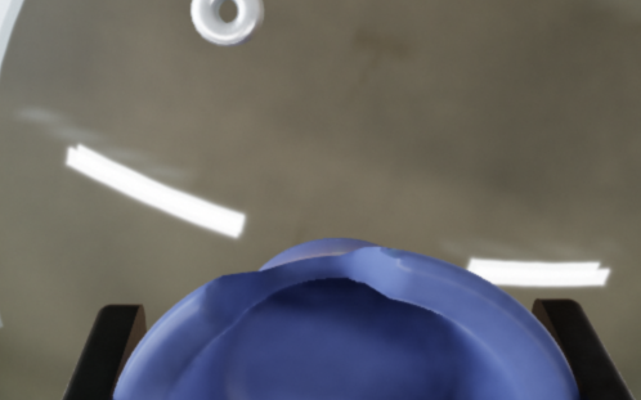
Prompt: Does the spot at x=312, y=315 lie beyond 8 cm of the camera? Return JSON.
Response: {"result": true}

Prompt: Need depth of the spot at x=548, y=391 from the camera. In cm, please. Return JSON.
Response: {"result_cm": 10.4}

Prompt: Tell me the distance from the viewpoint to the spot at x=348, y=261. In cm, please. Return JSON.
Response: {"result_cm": 10.6}

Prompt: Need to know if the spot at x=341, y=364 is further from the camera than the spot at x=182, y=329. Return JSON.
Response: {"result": true}

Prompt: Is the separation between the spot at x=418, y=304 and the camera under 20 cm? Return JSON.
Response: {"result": true}

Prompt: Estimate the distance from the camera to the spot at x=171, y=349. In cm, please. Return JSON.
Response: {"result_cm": 10.1}

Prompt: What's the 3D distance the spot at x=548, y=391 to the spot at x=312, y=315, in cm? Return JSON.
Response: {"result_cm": 3.4}

